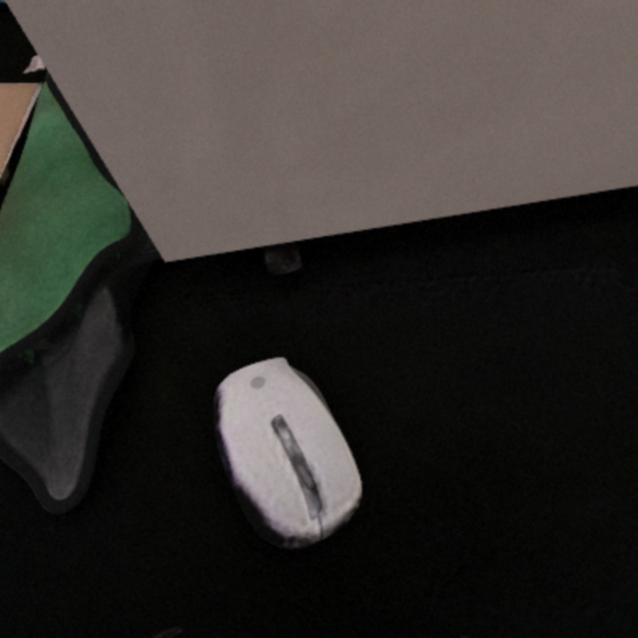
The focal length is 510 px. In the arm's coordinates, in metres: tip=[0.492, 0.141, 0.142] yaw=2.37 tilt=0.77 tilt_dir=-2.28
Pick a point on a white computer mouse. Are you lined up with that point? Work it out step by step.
White computer mouse: at (273, 399)
Spot straight below the gripper: (332, 613)
Offset right in the image ≈ -0.026 m
Offset up in the image ≈ 0.094 m
Image right, in the arm's axes = (cos(yaw), sin(yaw)) = (cos(2.37), sin(2.37)) = (-0.717, 0.697)
Image up, in the arm's axes = (-sin(yaw), cos(yaw)) = (-0.697, -0.717)
Move = offset right × image right + offset up × image up = -0.026 × (-0.717, 0.697) + 0.094 × (-0.697, -0.717) = (-0.047, -0.086) m
Target = tip + move = (0.492, 0.141) + (-0.047, -0.086) = (0.445, 0.055) m
Distance to move = √((-0.047)² + (-0.086)²) = 0.098 m
Lined up (within 0.02 m)? 0.098 ≥ 0.02, so no
